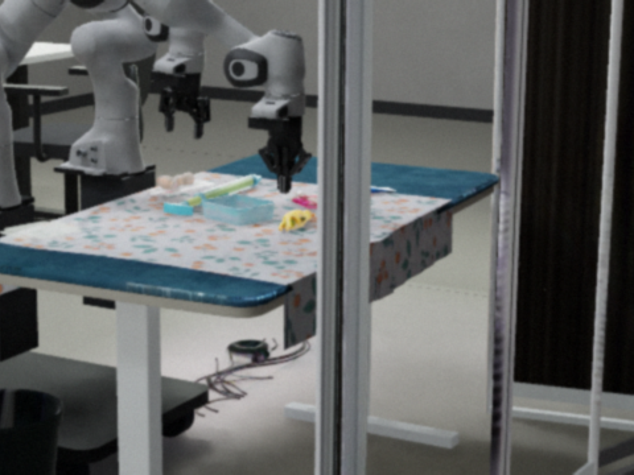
Operator: Depth ordering question: the beige wooden toy @ [175, 182] in front of point [197, 269] relative to the camera?
(1) No (2) Yes
Robot: (1)
Operator: Point [213, 300] and the clear blue plastic box @ [234, 213]: which is further from the camera?
(1) point [213, 300] (2) the clear blue plastic box @ [234, 213]
Robot: (2)
Operator: Tell me the distance from the camera to the yellow rubber chicken @ [293, 221].
(1) 3.41 metres (2) 2.12 metres
Robot: (1)
Operator: Along the viewing direction, how far away is point [112, 399]?
(1) 2.11 metres (2) 3.99 metres
Robot: (2)
Operator: checking depth order, point [50, 16] or point [149, 178] nearer the camera?
(1) point [50, 16] (2) point [149, 178]
Robot: (1)
Operator: Does point [188, 94] fall at a range of less than 7 metres from the camera?
(1) Yes (2) No
Robot: (1)
